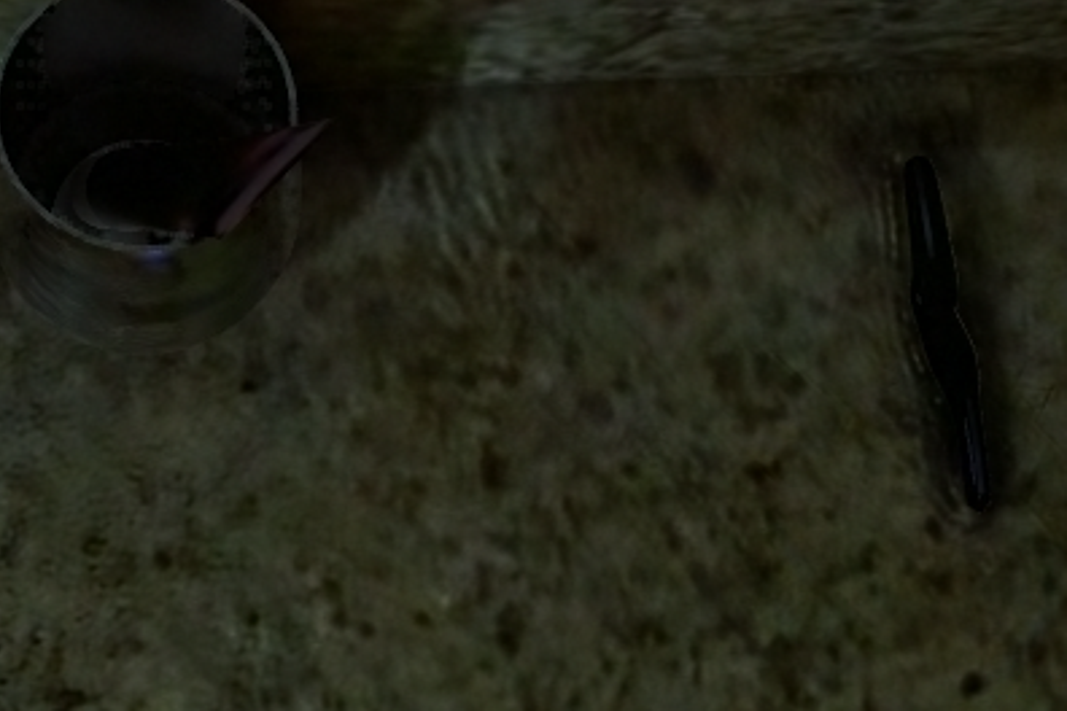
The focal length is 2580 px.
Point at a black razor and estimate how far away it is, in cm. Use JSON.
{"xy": [939, 262], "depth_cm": 78.2}
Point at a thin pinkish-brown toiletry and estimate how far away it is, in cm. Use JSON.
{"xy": [246, 165], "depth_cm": 65.4}
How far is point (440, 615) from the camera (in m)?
0.74
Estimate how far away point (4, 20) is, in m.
0.73
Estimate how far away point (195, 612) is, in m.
0.73
